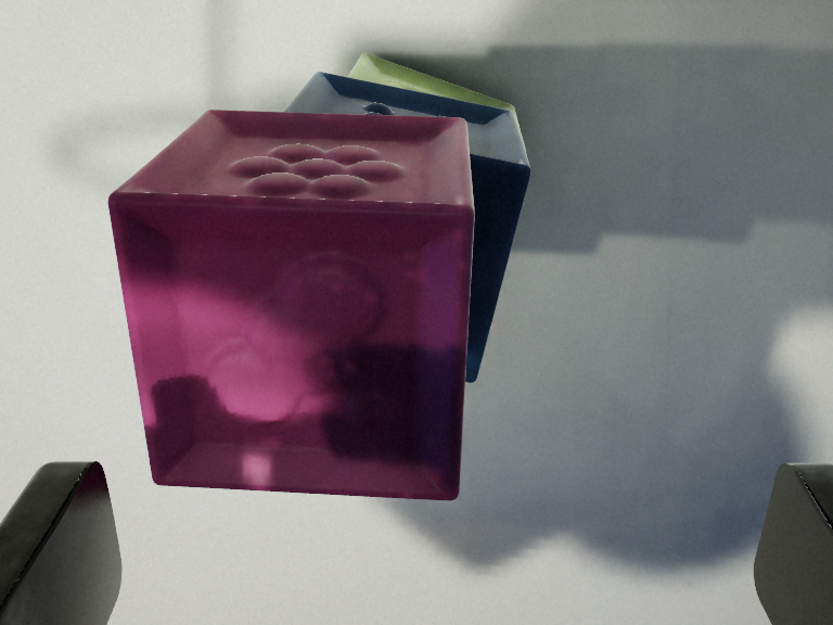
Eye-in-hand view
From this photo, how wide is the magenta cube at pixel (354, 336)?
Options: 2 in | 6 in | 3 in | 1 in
2 in
